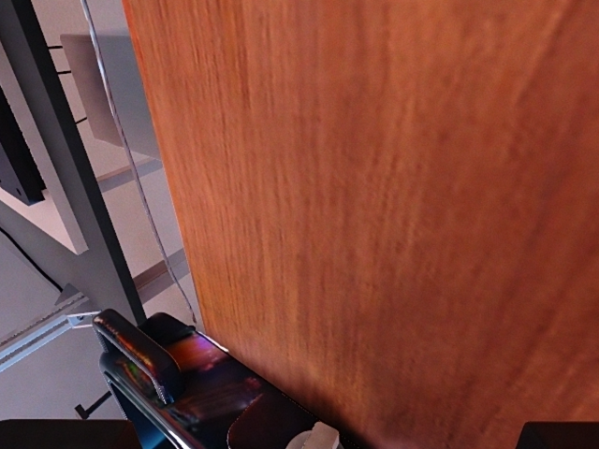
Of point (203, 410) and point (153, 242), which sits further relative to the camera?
point (153, 242)

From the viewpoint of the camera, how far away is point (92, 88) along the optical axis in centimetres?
57.1

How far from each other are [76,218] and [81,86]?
416 millimetres

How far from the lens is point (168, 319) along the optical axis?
23.0 cm

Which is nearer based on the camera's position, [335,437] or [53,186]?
[335,437]

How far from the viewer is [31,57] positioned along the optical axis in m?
0.201

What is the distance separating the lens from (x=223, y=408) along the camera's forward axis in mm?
177

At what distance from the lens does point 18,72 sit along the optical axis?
0.729ft

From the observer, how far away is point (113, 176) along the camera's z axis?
0.705 metres

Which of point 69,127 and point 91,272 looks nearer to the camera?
point 69,127

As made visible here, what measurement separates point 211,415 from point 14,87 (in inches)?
9.13

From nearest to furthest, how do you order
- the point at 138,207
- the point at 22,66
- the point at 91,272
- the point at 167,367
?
the point at 167,367 < the point at 22,66 < the point at 91,272 < the point at 138,207

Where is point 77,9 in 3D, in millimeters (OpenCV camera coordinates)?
(-869, -837, 1412)

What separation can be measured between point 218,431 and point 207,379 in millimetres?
29

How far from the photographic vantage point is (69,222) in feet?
0.919

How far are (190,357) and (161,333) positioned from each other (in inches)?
1.16

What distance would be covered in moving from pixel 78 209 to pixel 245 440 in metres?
0.209

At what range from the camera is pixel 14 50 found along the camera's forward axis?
21.1 cm

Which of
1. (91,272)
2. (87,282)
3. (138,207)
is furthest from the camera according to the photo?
(138,207)

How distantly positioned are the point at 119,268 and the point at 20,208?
0.147m

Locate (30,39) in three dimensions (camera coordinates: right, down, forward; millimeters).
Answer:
(-147, -101, 197)

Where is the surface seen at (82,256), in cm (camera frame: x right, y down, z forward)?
(-19.3, 2.9, 32.2)

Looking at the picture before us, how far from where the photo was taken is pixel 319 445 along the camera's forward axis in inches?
5.69
